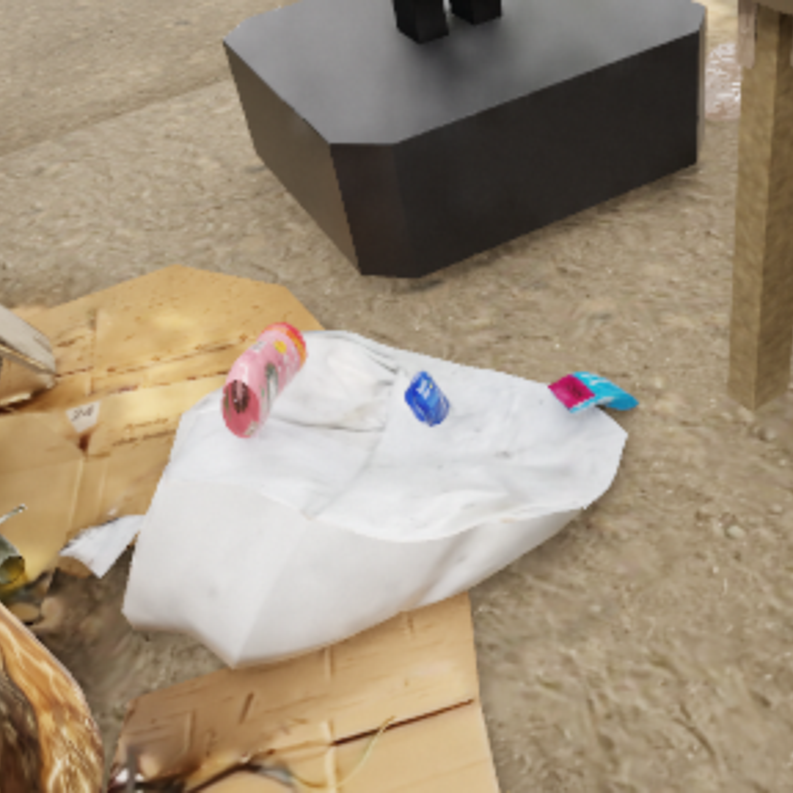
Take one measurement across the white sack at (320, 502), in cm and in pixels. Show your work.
Actual size ≈ 52.8 cm
Edges: (132, 625), (515, 377)
Size in pixels = √((515 − 132)² + (625 − 377)²) = 456 px
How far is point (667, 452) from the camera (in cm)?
114.3
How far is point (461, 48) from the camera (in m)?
1.48
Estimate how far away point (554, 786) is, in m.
0.87
